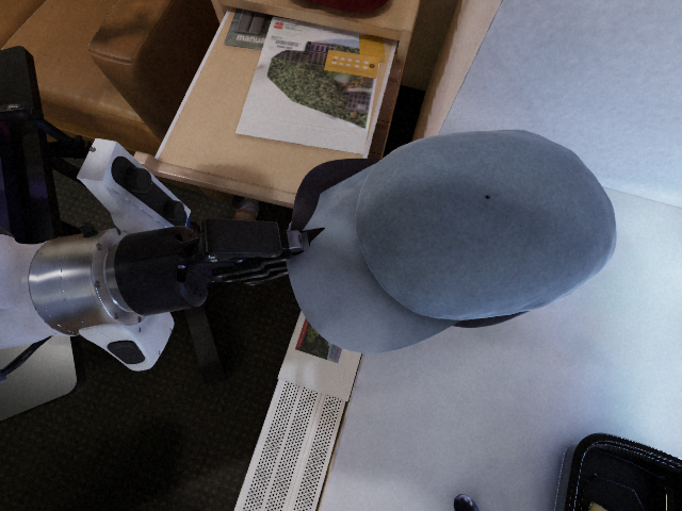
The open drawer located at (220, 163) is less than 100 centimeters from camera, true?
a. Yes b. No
a. Yes
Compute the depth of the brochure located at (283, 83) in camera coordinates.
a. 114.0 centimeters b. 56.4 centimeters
b. 56.4 centimeters
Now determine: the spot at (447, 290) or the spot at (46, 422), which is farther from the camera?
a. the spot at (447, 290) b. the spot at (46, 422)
b. the spot at (46, 422)
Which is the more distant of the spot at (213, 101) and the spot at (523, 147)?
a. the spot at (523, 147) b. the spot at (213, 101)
b. the spot at (213, 101)
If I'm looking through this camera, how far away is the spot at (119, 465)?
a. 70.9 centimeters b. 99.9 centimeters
b. 99.9 centimeters
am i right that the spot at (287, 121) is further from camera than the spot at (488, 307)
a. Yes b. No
a. Yes
